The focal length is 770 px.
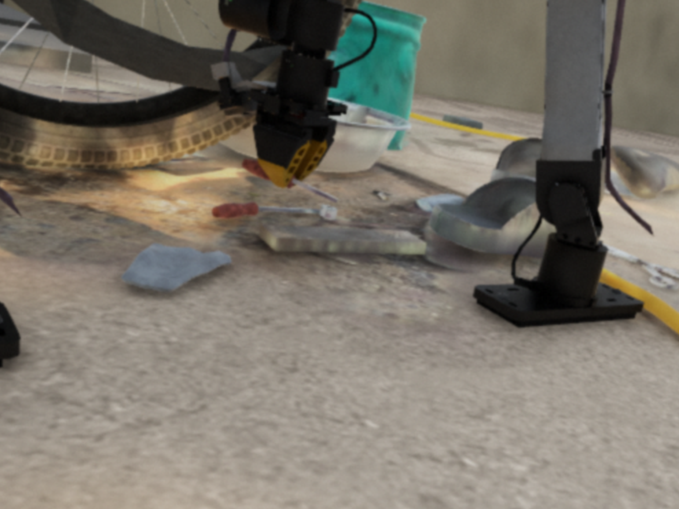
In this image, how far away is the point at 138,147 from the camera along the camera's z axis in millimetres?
1040

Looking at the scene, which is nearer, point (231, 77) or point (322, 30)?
point (322, 30)

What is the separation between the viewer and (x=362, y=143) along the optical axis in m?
1.228

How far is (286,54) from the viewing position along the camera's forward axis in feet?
2.699

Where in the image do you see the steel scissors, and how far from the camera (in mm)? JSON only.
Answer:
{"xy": [653, 271], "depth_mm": 1011}

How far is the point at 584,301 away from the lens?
0.750 metres

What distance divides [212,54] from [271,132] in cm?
25.9

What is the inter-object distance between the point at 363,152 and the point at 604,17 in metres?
0.574

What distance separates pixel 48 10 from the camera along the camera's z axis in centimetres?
89.1

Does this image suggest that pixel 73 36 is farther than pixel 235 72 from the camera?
Yes

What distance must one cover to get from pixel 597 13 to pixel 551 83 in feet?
0.239

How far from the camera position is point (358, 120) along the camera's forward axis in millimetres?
1465

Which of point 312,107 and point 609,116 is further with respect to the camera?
point 312,107

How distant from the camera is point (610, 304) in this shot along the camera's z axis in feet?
2.555

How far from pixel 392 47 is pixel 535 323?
3.060ft

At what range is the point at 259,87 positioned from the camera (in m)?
0.849

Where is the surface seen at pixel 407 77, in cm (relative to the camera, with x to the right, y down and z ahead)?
(14.1, -36.2, 159.0)

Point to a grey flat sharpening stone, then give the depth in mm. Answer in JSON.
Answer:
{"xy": [297, 234], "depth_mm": 832}

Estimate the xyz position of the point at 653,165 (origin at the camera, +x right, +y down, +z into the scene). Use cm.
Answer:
(72.3, -20.6, 172.5)
